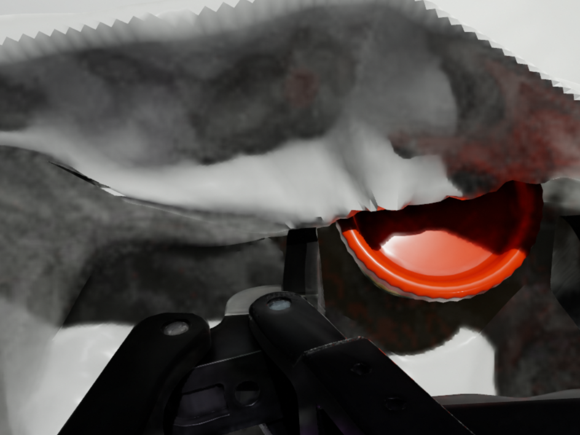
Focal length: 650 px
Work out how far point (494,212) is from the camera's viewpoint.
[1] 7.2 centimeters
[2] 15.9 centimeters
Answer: 2
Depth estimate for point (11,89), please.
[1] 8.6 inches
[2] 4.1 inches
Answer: 2
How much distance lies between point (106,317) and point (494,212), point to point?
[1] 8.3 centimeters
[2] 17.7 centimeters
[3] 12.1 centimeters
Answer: 3
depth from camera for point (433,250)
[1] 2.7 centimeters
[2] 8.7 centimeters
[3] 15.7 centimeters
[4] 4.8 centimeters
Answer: 3
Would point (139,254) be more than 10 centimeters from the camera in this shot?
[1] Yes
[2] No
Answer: 1
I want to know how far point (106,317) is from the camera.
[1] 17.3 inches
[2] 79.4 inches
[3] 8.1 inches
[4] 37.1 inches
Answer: 3
